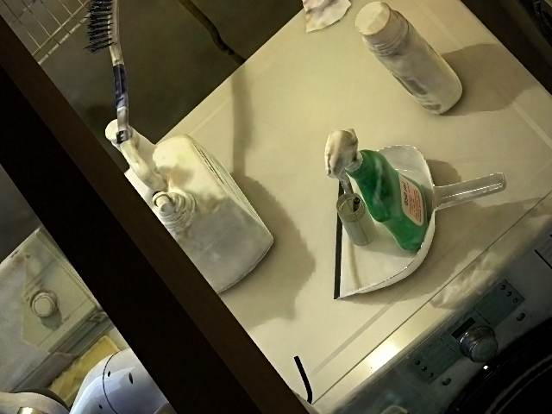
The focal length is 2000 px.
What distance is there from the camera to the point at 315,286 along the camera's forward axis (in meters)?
3.210

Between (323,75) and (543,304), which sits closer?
(543,304)

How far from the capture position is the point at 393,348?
3077mm

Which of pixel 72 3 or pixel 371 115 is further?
pixel 72 3

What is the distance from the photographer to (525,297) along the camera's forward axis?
3.094m

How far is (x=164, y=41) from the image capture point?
12.356 feet

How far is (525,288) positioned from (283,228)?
0.439 metres

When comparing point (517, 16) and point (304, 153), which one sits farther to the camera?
point (517, 16)

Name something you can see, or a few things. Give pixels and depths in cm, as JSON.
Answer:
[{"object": "white bottle", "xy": [428, 72], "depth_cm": 314.1}, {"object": "green spray bottle", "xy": [384, 197], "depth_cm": 304.7}]

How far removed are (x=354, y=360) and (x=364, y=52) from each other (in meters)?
0.569

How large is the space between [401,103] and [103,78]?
0.703 meters

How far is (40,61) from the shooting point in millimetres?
3379

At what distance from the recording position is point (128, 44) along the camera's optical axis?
3724 millimetres

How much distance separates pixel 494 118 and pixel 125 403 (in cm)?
78.5

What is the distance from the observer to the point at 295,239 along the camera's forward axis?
3274mm

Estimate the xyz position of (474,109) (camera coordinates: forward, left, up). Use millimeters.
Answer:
(3203, -318, 155)

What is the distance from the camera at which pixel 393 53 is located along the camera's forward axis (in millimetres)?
3116

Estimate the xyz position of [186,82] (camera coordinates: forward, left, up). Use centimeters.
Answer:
(385.9, 17.2, 24.1)
